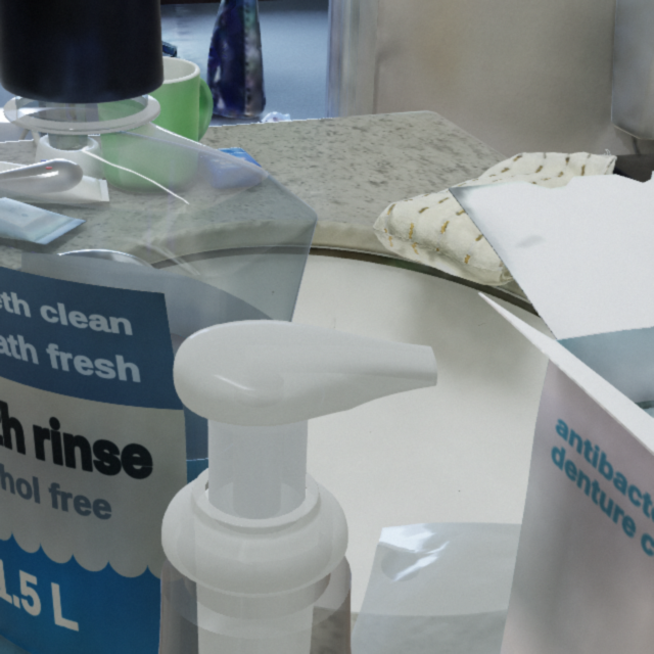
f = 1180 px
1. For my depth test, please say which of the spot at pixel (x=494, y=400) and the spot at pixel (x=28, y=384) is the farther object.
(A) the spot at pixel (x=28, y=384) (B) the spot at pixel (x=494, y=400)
B
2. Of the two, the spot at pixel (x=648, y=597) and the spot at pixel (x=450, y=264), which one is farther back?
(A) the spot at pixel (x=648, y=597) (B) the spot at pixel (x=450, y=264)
B
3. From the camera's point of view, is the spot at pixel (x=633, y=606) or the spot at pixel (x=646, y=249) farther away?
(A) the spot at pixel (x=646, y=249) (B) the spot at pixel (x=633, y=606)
A
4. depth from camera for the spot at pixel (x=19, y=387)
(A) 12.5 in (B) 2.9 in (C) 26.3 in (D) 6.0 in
A
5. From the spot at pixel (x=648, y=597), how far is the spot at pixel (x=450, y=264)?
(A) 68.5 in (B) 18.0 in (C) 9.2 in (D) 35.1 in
B
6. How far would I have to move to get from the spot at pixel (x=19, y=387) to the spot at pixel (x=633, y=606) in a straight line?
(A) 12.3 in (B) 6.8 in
B
